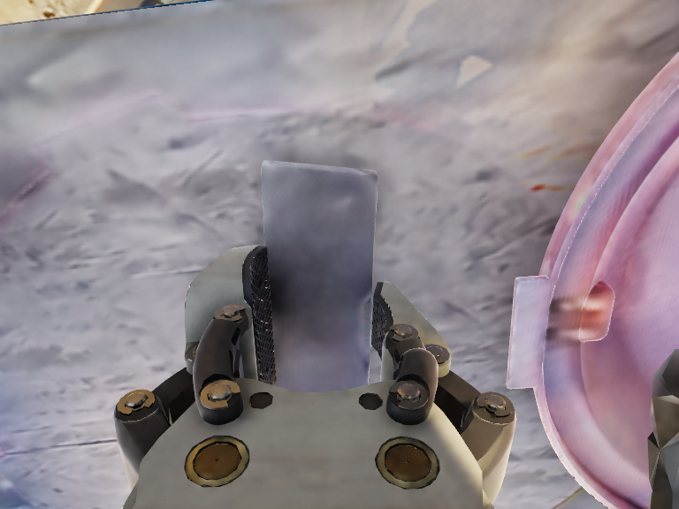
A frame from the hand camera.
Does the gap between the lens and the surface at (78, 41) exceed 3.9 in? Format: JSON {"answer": true}
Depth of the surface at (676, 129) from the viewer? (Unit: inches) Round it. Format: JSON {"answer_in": 7}
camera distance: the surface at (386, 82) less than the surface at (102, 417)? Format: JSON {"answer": true}
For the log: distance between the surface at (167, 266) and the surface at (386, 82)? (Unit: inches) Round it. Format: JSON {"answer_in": 5}
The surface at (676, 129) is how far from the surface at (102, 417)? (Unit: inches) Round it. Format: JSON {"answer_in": 12}
